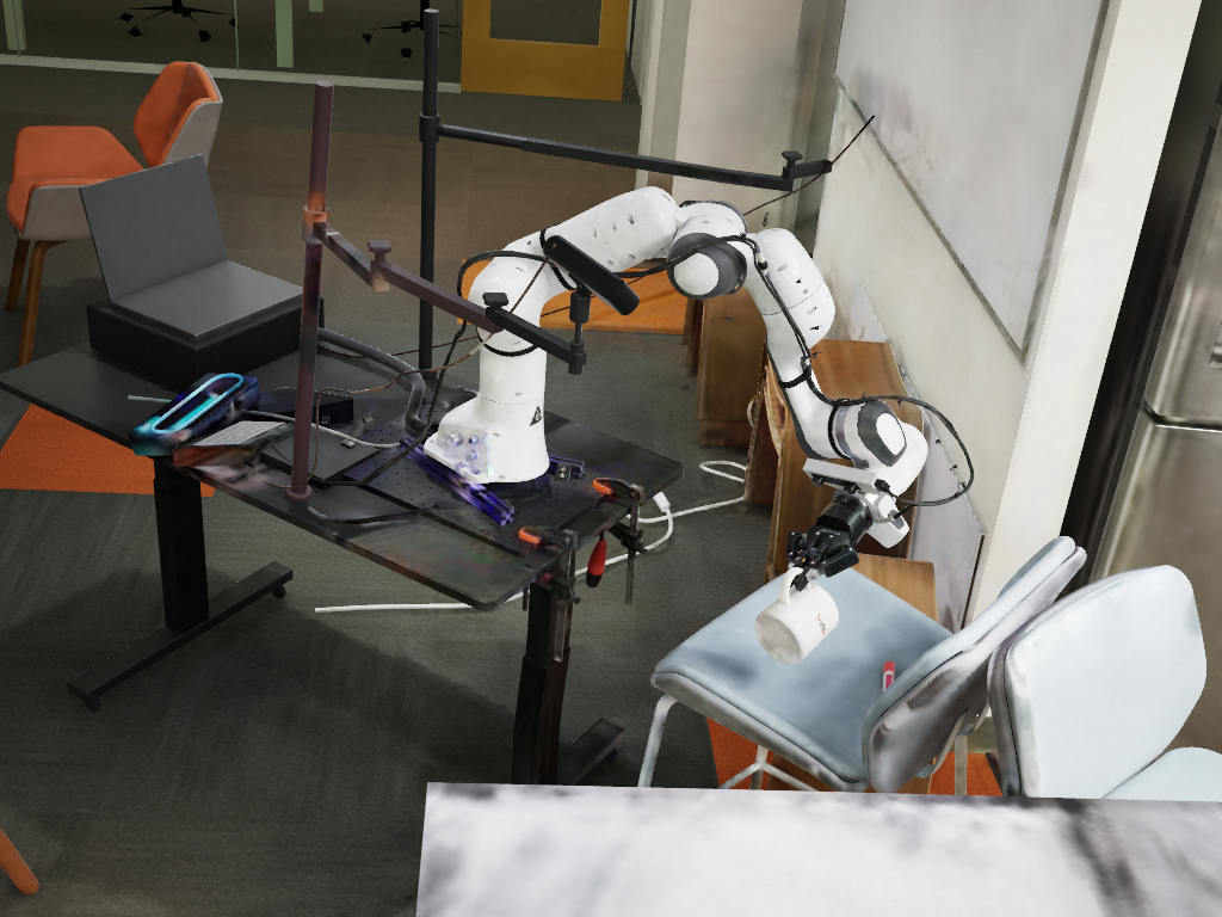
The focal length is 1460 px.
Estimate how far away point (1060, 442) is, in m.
2.847
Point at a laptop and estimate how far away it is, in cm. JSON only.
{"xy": [147, 222], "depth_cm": 292.4}
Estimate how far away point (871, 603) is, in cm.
255.9
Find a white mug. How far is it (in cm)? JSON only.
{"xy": [809, 619], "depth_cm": 226.4}
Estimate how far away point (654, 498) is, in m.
4.063
